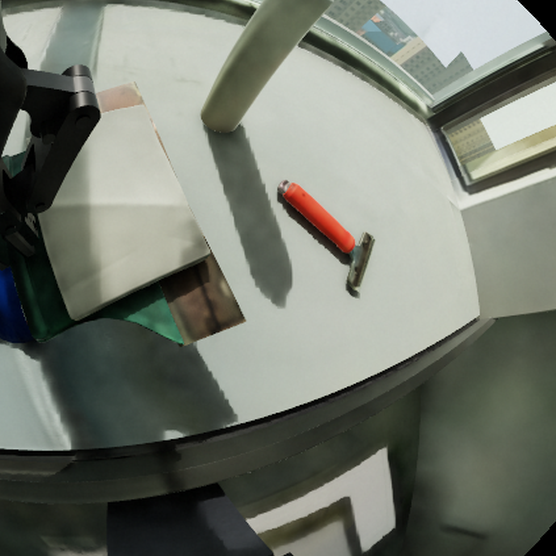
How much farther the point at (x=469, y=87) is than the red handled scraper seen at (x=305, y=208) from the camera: 27.0 centimetres.
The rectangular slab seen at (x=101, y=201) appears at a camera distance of 12.2 centimetres.
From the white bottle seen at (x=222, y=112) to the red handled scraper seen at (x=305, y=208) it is 16.0 centimetres.
